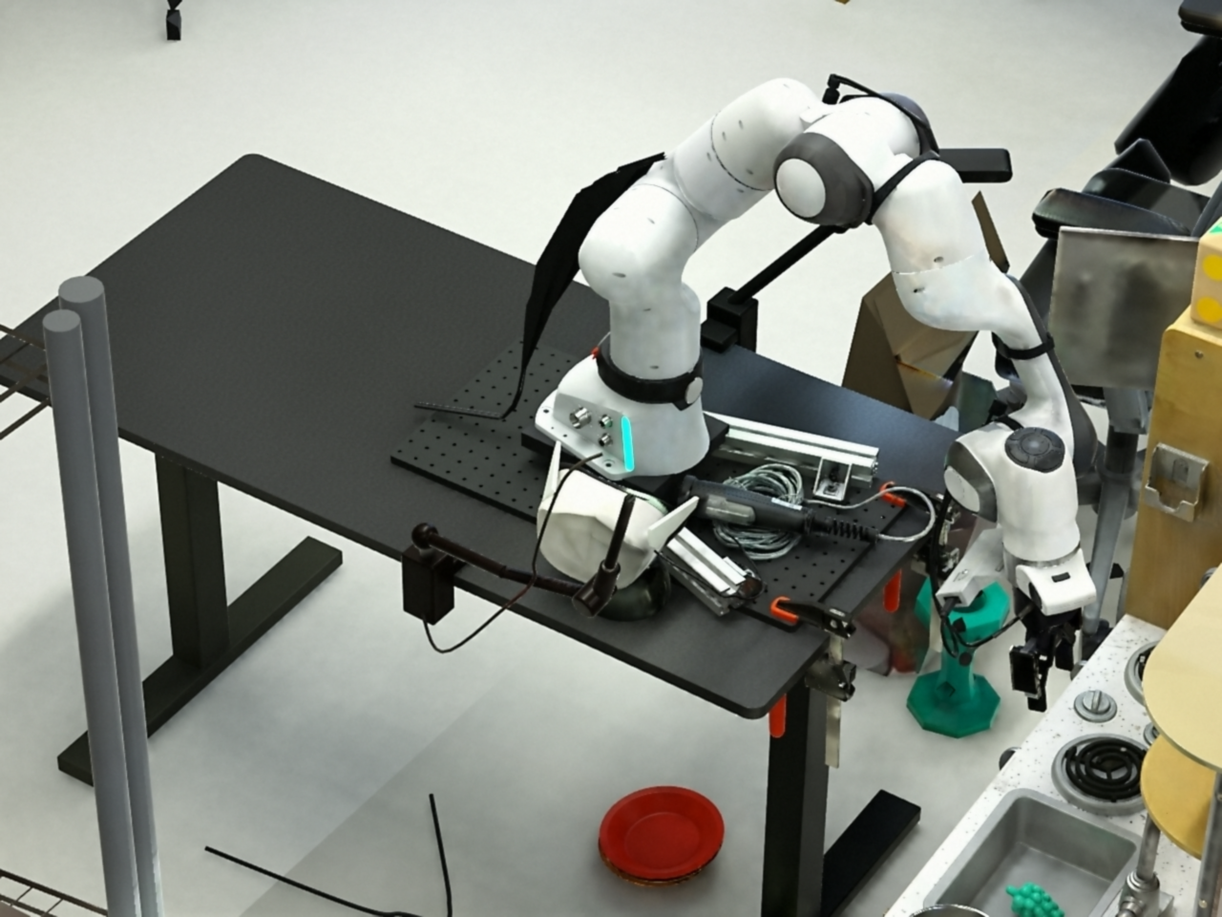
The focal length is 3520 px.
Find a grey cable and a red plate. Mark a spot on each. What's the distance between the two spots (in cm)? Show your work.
Grey cable: pixel (754, 478), depth ≈ 442.0 cm
Red plate: pixel (643, 830), depth ≈ 494.0 cm
Offset across the image ≈ 51.6 cm
Depth offset = 494.0 - 442.0 = 52.0 cm
Straight-line distance = √(offset across the image² + depth offset²) = √(51.6² + 52.0²) = 73.3 cm
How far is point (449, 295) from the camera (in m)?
4.769
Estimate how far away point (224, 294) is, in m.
4.766
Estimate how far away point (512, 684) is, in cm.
520.7
